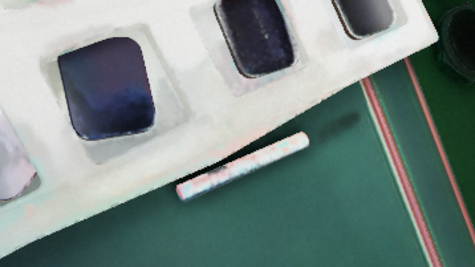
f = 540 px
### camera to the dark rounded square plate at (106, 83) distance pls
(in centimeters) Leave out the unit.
25.6

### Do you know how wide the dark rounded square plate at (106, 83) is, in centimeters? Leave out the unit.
3.8

